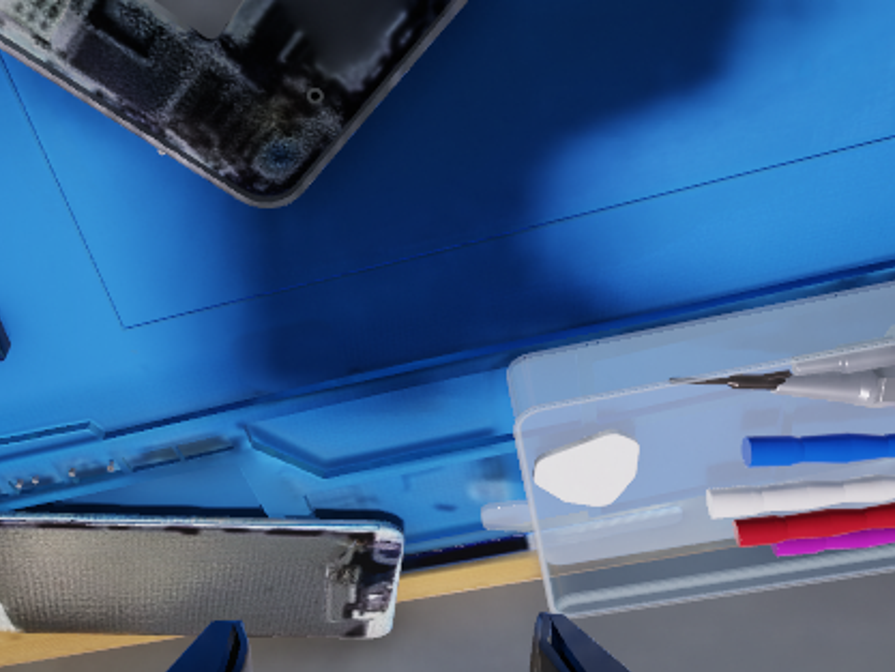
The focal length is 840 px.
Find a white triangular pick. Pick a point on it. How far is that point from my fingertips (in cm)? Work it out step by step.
Where the fingertips would meet: at (394, 667), depth ≈ 11.8 cm
White triangular pick: at (578, 471), depth ≈ 24.3 cm
Forward = object depth - fingertip depth = 24.3 - 11.8 = 12.5 cm
Right of the fingertips ≈ 5.9 cm
Down from the fingertips ≈ -1.5 cm
Distance = √(forward² + right² + down²) = √(12.5² + 5.9² + (-1.5)²) = 13.9 cm
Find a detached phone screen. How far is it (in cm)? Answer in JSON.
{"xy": [305, 595], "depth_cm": 29.5}
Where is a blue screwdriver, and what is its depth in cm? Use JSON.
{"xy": [765, 447], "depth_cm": 23.1}
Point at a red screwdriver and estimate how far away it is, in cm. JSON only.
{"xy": [883, 518], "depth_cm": 25.0}
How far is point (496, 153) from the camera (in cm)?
18.3
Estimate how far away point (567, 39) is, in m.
0.166
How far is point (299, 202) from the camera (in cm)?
19.1
